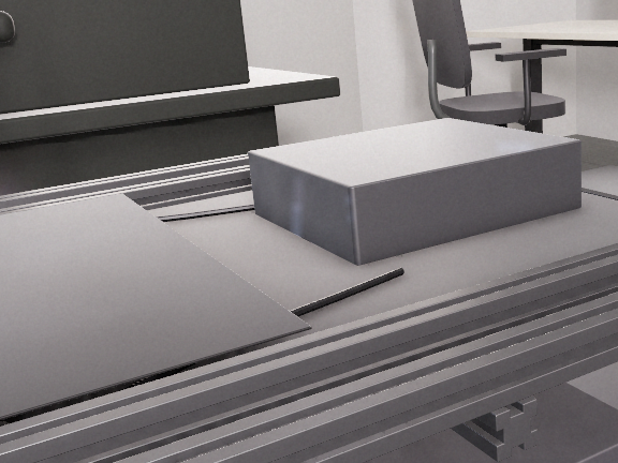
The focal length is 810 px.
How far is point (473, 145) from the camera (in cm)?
80.3
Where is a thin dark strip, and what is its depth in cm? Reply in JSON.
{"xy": [346, 294], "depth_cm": 61.3}
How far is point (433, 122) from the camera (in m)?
0.950
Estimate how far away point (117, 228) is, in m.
0.756
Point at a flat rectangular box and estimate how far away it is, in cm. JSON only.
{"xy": [477, 182], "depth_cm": 73.5}
